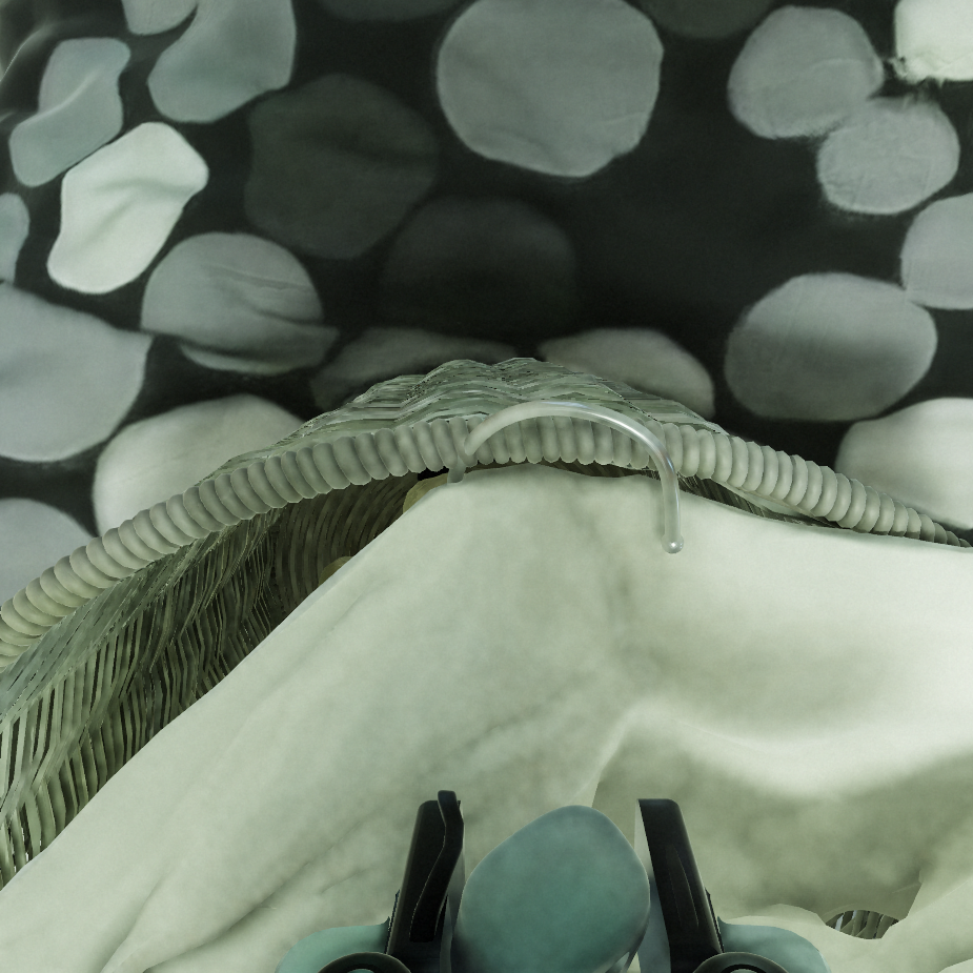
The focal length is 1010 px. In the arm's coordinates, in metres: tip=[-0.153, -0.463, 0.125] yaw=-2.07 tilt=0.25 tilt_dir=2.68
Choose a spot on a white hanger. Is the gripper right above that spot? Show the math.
White hanger: pixel (499, 419)
Spot straight below the gripper: (545, 733)
Gap right in the picture ~ -0.008 m
Gap up in the picture ~ 0.054 m
Picture right, in the arm's axes = (cos(yaw), sin(yaw)) = (cos(-2.07), sin(-2.07)) = (-0.479, -0.878)
Picture up, in the arm's axes = (-sin(yaw), cos(yaw)) = (0.878, -0.479)
Move = gap right * picture right + gap up * picture up = -0.008 * (-0.479, -0.878) + 0.054 * (0.878, -0.479) = (0.051, -0.019) m
Goal = tip + move = (-0.153, -0.463) + (0.051, -0.019) = (-0.102, -0.482) m
Distance to move = sqrt(0.051**2 + (-0.019)**2) = 0.054 m
Lined up (within 0.02 m)? 0.054 >= 0.02, so no
